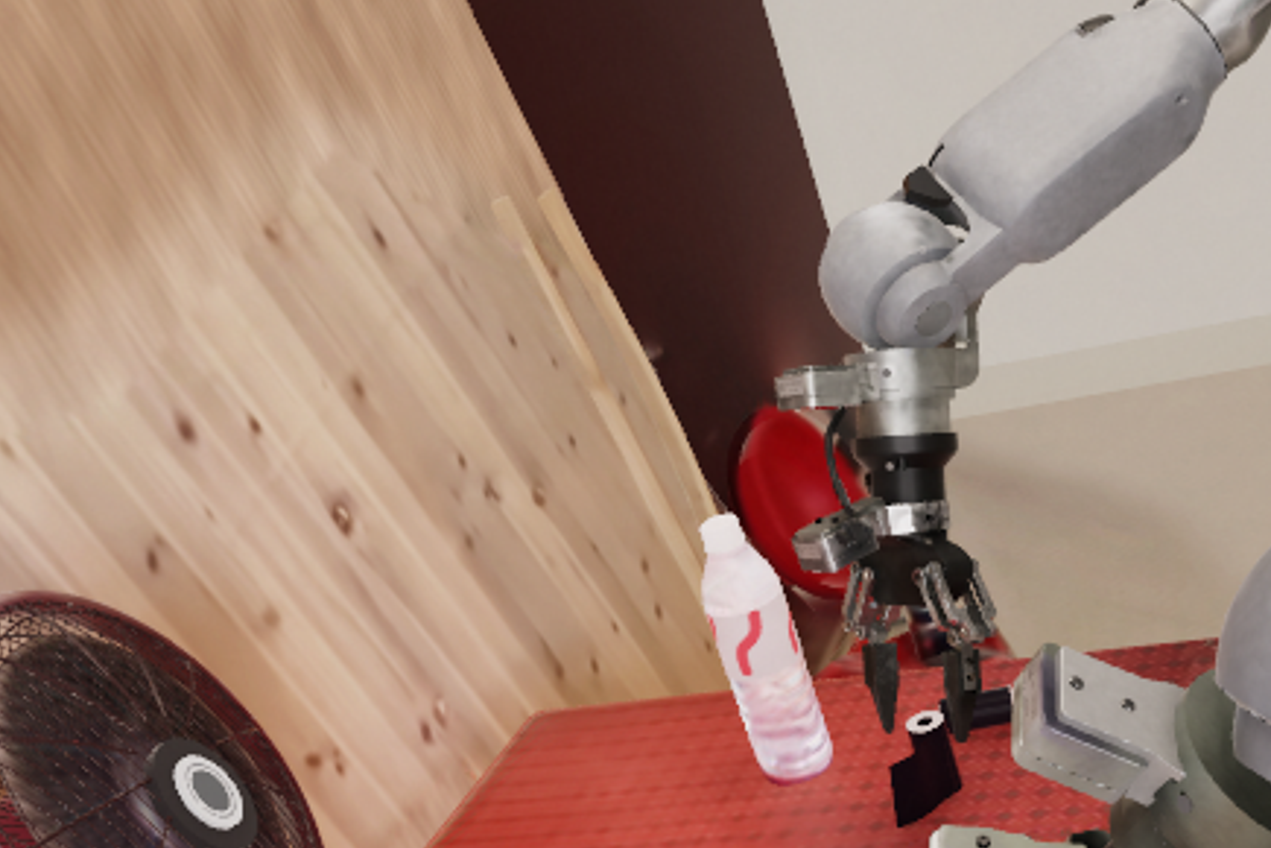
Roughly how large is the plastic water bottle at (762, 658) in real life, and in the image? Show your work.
True size ≈ 19.6 cm
Edges: (727, 553), (803, 780)
Size in the image = √((803 - 727)² + (780 - 553)²) = 239 px
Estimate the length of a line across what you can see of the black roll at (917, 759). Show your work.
True size ≈ 6.5 cm
Edges: (907, 722), (932, 809)
Size in the image = √((932 - 907)² + (809 - 722)²) = 91 px
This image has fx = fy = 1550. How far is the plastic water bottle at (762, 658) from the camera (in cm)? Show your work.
Depth = focal length × true size / size in the image = 1550 × 19.6 / 239 = 127.1 cm
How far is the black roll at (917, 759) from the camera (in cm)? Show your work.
Depth = focal length × true size / size in the image = 1550 × 6.5 / 91 = 110.7 cm
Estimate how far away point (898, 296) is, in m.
0.982
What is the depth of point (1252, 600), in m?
0.494
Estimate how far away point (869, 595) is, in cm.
103.9
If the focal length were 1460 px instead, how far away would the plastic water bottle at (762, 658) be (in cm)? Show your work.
Depth = focal length × true size / size in the image = 1460 × 19.6 / 239 = 119.7 cm
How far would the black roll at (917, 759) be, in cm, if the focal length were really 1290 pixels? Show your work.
Depth = focal length × true size / size in the image = 1290 × 6.5 / 91 = 92.1 cm
